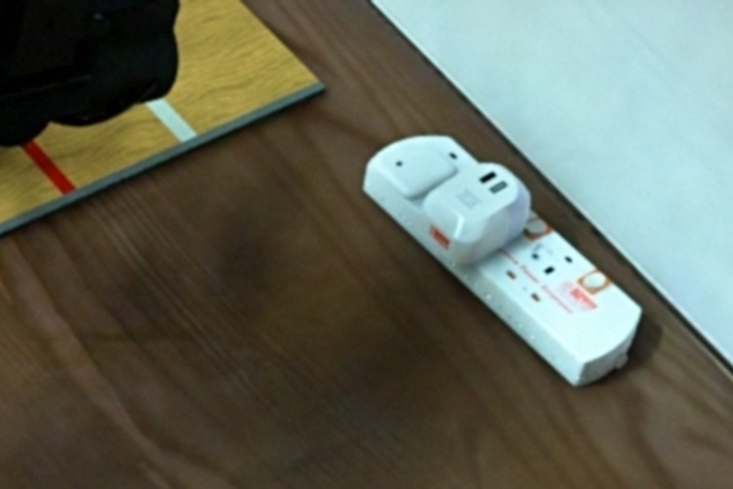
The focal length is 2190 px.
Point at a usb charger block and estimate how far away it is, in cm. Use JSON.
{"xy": [485, 222], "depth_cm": 132.8}
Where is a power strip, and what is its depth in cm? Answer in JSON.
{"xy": [409, 181], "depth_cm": 137.4}
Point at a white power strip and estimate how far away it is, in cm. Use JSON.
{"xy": [601, 334], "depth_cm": 132.7}
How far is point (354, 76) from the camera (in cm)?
147.3
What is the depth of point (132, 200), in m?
1.371
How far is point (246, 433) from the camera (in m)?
1.272
